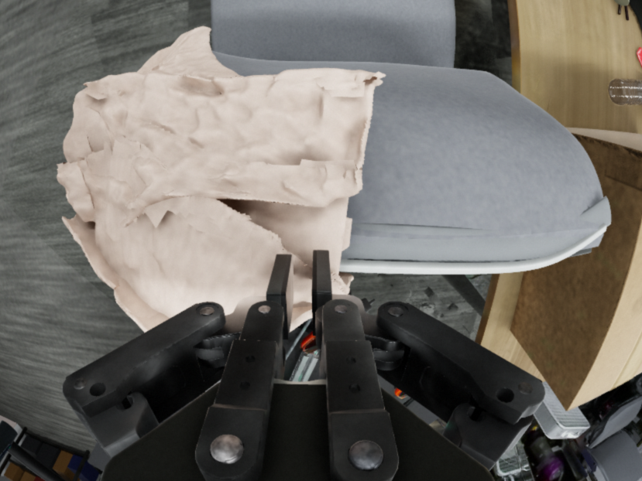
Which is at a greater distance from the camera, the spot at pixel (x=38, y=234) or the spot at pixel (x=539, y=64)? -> Of the spot at pixel (x=38, y=234) and the spot at pixel (x=539, y=64), the camera is farther from the spot at pixel (x=38, y=234).
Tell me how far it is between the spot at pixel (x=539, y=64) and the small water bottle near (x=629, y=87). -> The straight-line distance between the spot at pixel (x=539, y=64) and the small water bottle near (x=629, y=87) is 9.0 in.
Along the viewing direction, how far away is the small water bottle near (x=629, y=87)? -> The distance from the camera to the small water bottle near (x=629, y=87) is 15.2 in.
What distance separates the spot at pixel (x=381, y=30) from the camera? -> The spot at pixel (x=381, y=30) appears at a camera distance of 22.0 in.
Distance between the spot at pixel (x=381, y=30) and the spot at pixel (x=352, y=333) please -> The spot at pixel (x=352, y=333) lies at a distance from the spot at pixel (x=381, y=30) of about 26.1 in.
